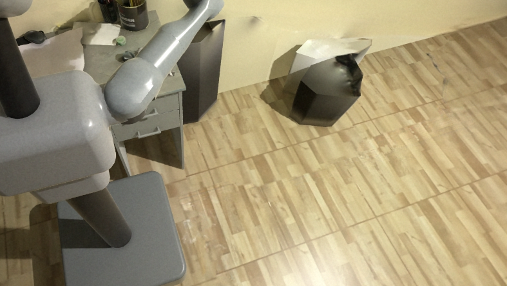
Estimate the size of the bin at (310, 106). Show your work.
Real span ≈ 53.5 cm
Opposite edges: (295, 121), (355, 61)
Span in pixels = √((355 − 295)² + (121 − 61)²) = 85 px
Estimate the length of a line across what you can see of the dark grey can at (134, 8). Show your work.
Real span ≈ 12.6 cm
Opposite edges: (119, 12), (147, 6)
Span in pixels = √((147 − 119)² + (12 − 6)²) = 29 px
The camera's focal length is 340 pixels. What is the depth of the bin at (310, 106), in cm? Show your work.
Depth = focal length × real span ÷ span in pixels = 340 × 53.5 ÷ 85 = 214.0 cm
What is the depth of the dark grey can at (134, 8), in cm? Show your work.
Depth = focal length × real span ÷ span in pixels = 340 × 12.6 ÷ 29 = 147.7 cm
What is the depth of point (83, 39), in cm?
150.6
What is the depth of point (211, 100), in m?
2.322
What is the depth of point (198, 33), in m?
1.724
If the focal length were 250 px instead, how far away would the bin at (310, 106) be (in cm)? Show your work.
Depth = focal length × real span ÷ span in pixels = 250 × 53.5 ÷ 85 = 157.4 cm
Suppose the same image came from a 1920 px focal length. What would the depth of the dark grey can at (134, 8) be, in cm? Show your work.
Depth = focal length × real span ÷ span in pixels = 1920 × 12.6 ÷ 29 = 834.2 cm
